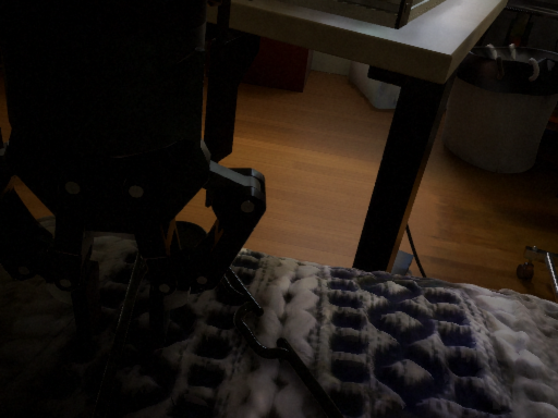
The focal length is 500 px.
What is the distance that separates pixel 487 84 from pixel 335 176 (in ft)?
2.10

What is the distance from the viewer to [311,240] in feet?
4.68

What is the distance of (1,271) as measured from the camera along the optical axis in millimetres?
325

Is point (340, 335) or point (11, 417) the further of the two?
point (340, 335)

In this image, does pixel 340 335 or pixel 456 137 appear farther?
pixel 456 137

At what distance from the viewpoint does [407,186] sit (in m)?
0.77

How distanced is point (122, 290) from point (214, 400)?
0.10m

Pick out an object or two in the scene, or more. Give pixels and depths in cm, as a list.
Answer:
- dark clothes hanger [252, 342]: 27.1 cm

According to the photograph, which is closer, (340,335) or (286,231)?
(340,335)

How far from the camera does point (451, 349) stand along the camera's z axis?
11.62 inches

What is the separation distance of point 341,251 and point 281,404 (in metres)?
1.16

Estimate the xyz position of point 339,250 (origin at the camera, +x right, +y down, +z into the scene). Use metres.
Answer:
(0.168, 0.117, 1.399)

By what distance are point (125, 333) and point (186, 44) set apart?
16.4cm

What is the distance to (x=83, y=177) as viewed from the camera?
0.20 meters

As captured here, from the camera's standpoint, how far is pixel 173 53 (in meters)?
0.17

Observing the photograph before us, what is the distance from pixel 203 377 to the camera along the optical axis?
260mm

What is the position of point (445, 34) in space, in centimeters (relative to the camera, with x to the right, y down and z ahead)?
(16.7, -17.5, 50.3)

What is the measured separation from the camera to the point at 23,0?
14.9 centimetres
